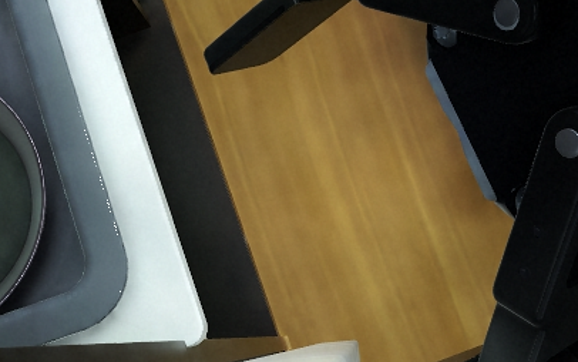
Operator: So how far away from us is the spot at (306, 138) in this picture? Report lengths in centimetres. Answer in JSON.
Robot: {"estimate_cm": 93.1}
Operator: Determine whether the spot at (504, 17) or the spot at (417, 355) is closer to the camera. Answer in JSON.
Robot: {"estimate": "spot at (504, 17)"}
Operator: Checking: how far is the spot at (27, 124) from my camera right now? Report lengths in centimetres. Answer in JSON.
Robot: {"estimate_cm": 47.4}
Operator: Along the viewing direction, how far away is the spot at (184, 281)? Report lengths in centimetres. Answer in JSON.
Robot: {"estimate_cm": 38.9}
